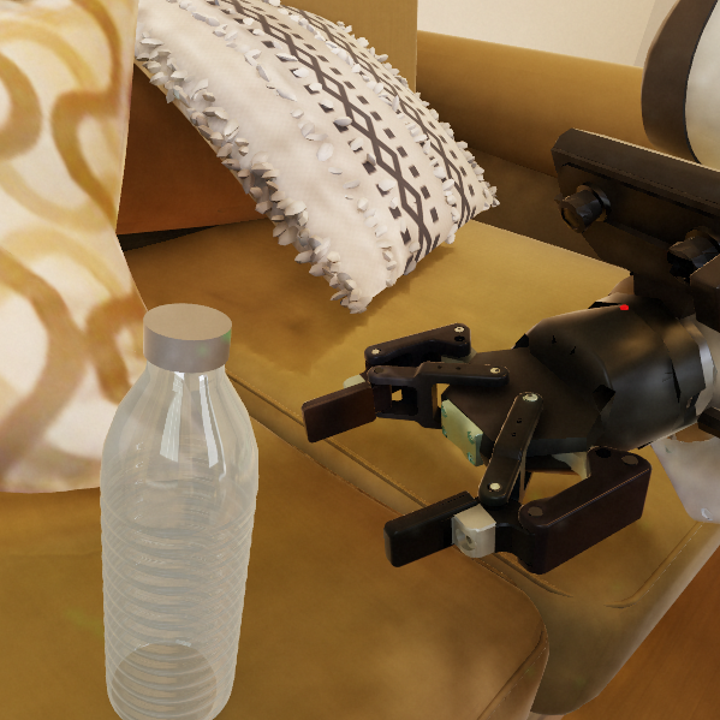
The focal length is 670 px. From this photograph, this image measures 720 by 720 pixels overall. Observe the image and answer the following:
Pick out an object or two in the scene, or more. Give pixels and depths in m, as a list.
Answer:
- water bottle (168,442): 0.217 m
- white textured pillow (275,100): 0.622 m

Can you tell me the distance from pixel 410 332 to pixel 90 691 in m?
0.475

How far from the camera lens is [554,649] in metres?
0.441

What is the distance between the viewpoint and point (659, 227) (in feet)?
0.972

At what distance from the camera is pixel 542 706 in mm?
464

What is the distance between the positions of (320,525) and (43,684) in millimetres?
203

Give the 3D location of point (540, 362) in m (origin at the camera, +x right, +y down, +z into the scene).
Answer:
(0.085, 0.003, 0.335)

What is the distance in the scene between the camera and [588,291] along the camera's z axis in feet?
2.927

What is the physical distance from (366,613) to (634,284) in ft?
0.742

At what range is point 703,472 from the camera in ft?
1.126

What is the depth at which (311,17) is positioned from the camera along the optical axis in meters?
0.883

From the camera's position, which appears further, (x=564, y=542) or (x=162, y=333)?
(x=564, y=542)

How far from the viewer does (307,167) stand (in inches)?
23.49

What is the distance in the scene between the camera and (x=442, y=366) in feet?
1.092

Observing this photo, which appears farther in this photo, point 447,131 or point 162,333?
point 447,131

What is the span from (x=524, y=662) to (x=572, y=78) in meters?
0.928

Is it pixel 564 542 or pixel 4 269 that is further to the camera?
pixel 4 269

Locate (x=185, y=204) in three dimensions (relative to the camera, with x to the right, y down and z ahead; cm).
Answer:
(-21.6, -18.8, 82.0)
